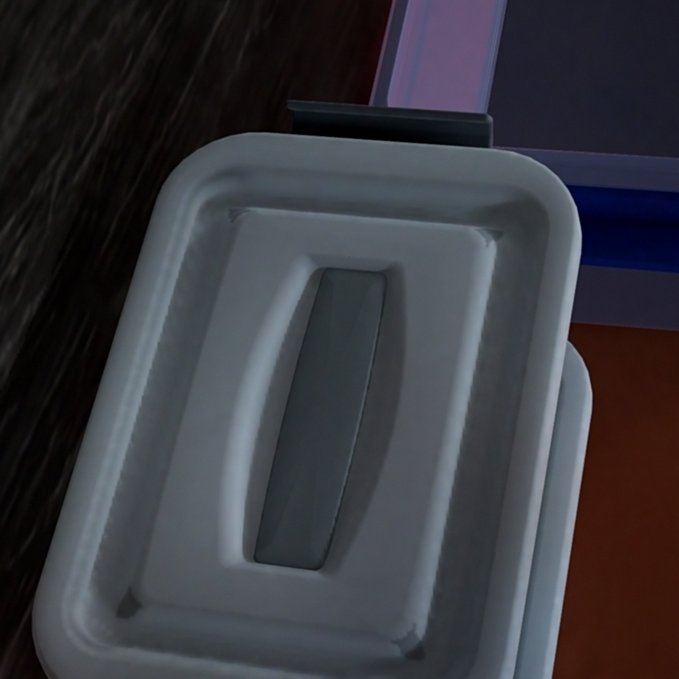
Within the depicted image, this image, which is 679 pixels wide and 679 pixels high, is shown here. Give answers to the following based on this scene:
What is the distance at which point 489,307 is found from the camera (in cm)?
64.5

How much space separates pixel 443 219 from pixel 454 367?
0.071m

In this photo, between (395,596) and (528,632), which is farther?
(528,632)

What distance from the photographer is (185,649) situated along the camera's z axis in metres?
0.595

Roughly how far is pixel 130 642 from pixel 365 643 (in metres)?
0.083

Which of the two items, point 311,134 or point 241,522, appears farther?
point 311,134

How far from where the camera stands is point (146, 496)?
626 mm

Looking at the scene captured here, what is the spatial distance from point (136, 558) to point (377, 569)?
8.7 cm

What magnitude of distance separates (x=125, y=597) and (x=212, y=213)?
0.166 meters

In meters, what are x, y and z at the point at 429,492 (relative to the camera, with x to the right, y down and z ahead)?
(0.032, 0.054, 0.604)

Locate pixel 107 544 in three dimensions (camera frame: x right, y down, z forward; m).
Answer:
(-0.084, 0.074, 0.620)

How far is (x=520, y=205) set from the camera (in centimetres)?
66.4

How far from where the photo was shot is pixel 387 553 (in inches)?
23.42

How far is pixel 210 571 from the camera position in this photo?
0.602 metres

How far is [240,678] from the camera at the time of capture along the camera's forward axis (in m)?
0.579

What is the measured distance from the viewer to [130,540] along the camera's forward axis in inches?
24.38

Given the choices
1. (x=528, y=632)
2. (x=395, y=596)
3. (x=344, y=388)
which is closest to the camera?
(x=395, y=596)

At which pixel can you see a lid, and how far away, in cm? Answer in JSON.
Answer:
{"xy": [339, 396], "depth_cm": 63.2}
